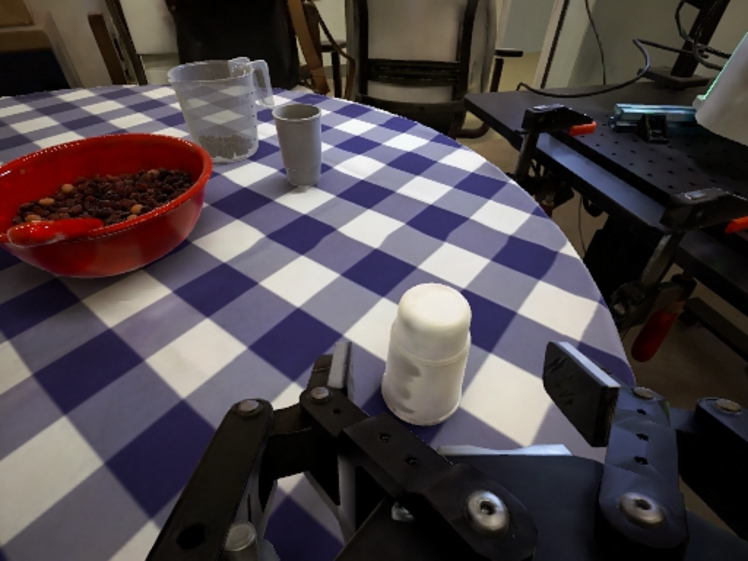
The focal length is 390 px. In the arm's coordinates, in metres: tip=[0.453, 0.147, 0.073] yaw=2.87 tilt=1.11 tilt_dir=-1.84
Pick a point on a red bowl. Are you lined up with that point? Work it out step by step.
Red bowl: at (143, 247)
Spot straight below the gripper: (435, 392)
Error right in the image ≈ -0.187 m
Error up in the image ≈ 0.109 m
Image right, in the arm's axes = (cos(yaw), sin(yaw)) = (cos(2.87), sin(2.87)) = (-0.963, 0.268)
Image up, in the arm's axes = (-sin(yaw), cos(yaw)) = (-0.268, -0.963)
Move = error right × image right + error up × image up = -0.187 × (-0.963, 0.268) + 0.109 × (-0.268, -0.963) = (0.151, -0.155) m
Goal = tip + move = (0.453, 0.147) + (0.151, -0.155) = (0.604, -0.008) m
Distance to move = √(0.151² + (-0.155)²) = 0.216 m
Lined up (within 0.02 m)? 0.216 ≥ 0.02, so no
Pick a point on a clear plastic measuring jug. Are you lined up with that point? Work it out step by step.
Clear plastic measuring jug: at (224, 123)
Spot straight below the gripper: (435, 392)
Error right in the image ≈ -0.182 m
Error up in the image ≈ 0.299 m
Image right, in the arm's axes = (cos(yaw), sin(yaw)) = (cos(2.87), sin(2.87)) = (-0.963, 0.268)
Image up, in the arm's axes = (-sin(yaw), cos(yaw)) = (-0.268, -0.963)
Move = error right × image right + error up × image up = -0.182 × (-0.963, 0.268) + 0.299 × (-0.268, -0.963) = (0.095, -0.337) m
Goal = tip + move = (0.453, 0.147) + (0.095, -0.337) = (0.548, -0.190) m
Distance to move = √(0.095² + (-0.337)²) = 0.350 m
Lined up (within 0.02 m)? 0.350 ≥ 0.02, so no
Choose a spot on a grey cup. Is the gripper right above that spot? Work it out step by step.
Grey cup: at (307, 133)
Spot straight below the gripper: (435, 392)
Error right in the image ≈ -0.090 m
Error up in the image ≈ 0.245 m
Image right, in the arm's axes = (cos(yaw), sin(yaw)) = (cos(2.87), sin(2.87)) = (-0.963, 0.268)
Image up, in the arm's axes = (-sin(yaw), cos(yaw)) = (-0.268, -0.963)
Move = error right × image right + error up × image up = -0.090 × (-0.963, 0.268) + 0.245 × (-0.268, -0.963) = (0.021, -0.260) m
Goal = tip + move = (0.453, 0.147) + (0.021, -0.260) = (0.474, -0.113) m
Distance to move = √(0.021² + (-0.260)²) = 0.261 m
Lined up (within 0.02 m)? 0.261 ≥ 0.02, so no
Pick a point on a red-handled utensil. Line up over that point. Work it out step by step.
Red-handled utensil: at (44, 234)
Spot straight below the gripper: (435, 392)
Error right in the image ≈ -0.185 m
Error up in the image ≈ 0.046 m
Image right, in the arm's axes = (cos(yaw), sin(yaw)) = (cos(2.87), sin(2.87)) = (-0.963, 0.268)
Image up, in the arm's axes = (-sin(yaw), cos(yaw)) = (-0.268, -0.963)
Move = error right × image right + error up × image up = -0.185 × (-0.963, 0.268) + 0.046 × (-0.268, -0.963) = (0.166, -0.094) m
Goal = tip + move = (0.453, 0.147) + (0.166, -0.094) = (0.619, 0.053) m
Distance to move = √(0.166² + (-0.094)²) = 0.191 m
Lined up before the move (within 0.02 m)? 0.191 ≥ 0.02, so no
